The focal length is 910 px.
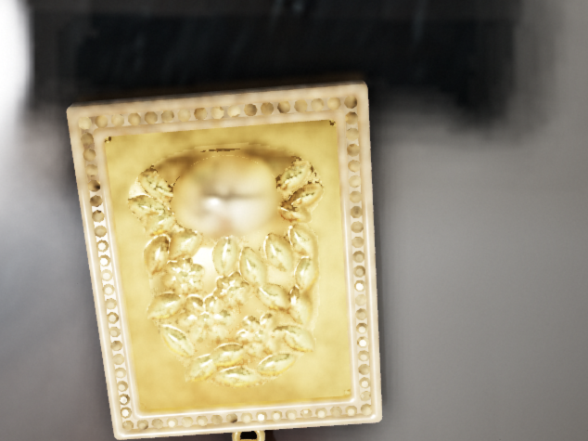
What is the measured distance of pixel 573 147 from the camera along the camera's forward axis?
121 mm

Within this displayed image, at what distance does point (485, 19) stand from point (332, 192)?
0.029 meters

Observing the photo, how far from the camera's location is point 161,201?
0.118m

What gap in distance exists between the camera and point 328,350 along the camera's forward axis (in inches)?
4.95

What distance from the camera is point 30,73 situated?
11.5cm

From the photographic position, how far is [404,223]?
124 mm

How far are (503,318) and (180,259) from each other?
0.151 feet

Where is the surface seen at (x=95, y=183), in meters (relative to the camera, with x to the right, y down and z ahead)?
(-0.026, -0.005, 0.116)

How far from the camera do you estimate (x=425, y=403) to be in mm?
132

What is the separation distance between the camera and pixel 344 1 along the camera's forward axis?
114 mm

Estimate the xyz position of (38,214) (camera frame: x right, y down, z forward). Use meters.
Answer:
(-0.035, -0.001, 0.121)

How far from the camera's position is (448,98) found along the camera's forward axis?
118 millimetres
